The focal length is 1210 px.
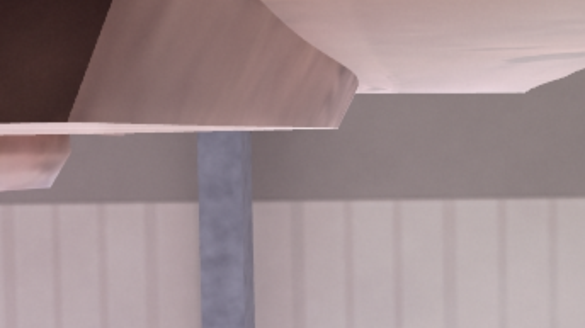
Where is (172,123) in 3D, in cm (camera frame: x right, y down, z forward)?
(-1.6, -0.5, 16.2)

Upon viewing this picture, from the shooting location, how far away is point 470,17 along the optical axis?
230mm

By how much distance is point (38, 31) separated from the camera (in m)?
0.106

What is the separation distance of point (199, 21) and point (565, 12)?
9.2 cm

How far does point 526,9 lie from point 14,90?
5.03 inches

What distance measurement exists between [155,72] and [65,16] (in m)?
0.032

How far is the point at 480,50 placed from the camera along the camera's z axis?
32.3cm

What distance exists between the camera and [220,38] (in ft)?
0.569

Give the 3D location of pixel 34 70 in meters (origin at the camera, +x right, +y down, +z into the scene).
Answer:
(-0.023, -0.008, 0.106)

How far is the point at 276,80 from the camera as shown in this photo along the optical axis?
267mm

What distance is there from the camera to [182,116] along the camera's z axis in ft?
0.552

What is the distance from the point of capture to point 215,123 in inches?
8.02

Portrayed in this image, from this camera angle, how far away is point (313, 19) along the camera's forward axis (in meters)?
0.235

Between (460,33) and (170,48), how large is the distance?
0.450 ft

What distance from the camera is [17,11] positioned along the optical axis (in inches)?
4.18

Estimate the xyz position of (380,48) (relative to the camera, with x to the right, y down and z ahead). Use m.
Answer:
(0.023, -0.030, 0.318)

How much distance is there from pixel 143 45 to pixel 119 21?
0.014 m
